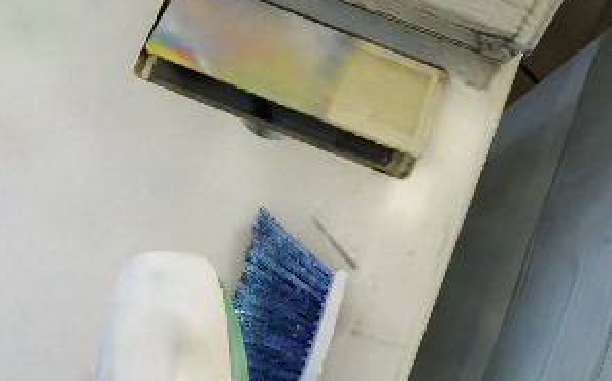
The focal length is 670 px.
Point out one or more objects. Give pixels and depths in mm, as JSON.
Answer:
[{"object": "shiny rectangular plate", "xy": [322, 66], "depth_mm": 513}]

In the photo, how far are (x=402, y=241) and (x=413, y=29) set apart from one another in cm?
16.9

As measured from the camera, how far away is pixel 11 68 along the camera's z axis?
49.9 centimetres

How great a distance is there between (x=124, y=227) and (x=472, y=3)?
0.960ft

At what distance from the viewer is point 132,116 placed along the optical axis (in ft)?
1.655

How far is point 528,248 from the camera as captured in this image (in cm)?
65.3

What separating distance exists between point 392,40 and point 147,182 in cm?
22.1

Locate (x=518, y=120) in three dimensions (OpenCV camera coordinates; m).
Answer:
(0.250, -0.083, 0.862)

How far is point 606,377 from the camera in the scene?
17.46 inches

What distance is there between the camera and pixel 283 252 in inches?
18.73

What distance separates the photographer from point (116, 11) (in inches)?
20.43

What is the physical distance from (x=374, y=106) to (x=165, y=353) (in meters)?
0.407

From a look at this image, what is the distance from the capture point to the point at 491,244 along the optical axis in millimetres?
752

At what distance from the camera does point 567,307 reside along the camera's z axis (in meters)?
0.532

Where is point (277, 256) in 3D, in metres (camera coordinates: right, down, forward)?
(-0.021, 0.045, 0.457)
